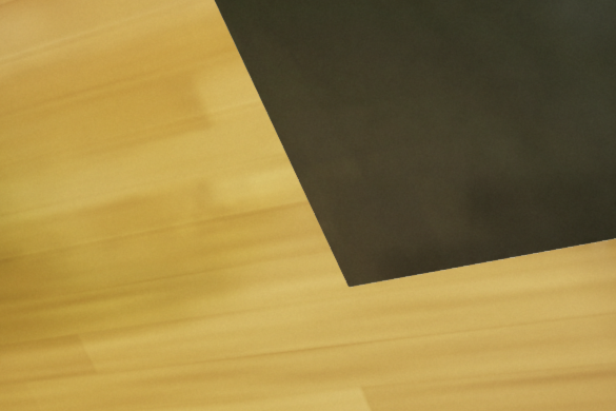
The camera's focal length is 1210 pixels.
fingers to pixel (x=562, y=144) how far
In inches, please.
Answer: 17.1 inches
